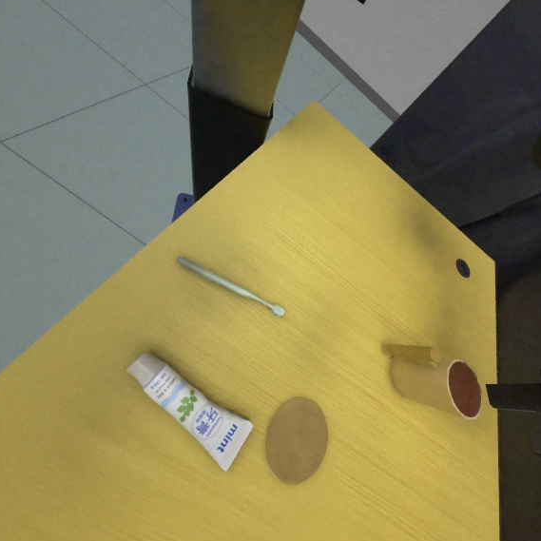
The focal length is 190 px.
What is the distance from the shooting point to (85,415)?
0.237 meters

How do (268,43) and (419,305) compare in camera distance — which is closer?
(268,43)

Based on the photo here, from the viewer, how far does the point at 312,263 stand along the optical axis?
38.2cm

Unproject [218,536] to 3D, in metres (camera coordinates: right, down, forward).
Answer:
(-0.058, 0.302, 0.248)

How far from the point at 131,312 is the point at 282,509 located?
0.323m

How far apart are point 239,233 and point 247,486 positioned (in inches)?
13.78

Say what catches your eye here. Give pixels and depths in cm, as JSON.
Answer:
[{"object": "round brown coaster", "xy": [287, 446], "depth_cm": 29.0}, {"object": "beige cup", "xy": [411, 367], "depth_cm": 34.1}, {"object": "white toothpaste tube", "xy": [193, 407], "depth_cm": 24.2}, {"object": "light green toothbrush", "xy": [189, 264], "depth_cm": 29.6}]

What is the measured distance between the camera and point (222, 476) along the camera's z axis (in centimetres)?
26.2

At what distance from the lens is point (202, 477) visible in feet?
0.838

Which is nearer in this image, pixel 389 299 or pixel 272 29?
pixel 272 29

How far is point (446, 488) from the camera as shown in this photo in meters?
0.355

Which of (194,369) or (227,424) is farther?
(194,369)

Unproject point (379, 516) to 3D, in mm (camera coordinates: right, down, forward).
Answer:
(165, 364, 309)

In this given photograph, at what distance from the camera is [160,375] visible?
238mm

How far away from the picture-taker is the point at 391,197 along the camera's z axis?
1.721 ft

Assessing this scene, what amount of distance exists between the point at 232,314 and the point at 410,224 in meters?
0.535

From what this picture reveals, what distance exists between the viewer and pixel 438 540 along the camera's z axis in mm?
328

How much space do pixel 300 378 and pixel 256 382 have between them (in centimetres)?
7.3
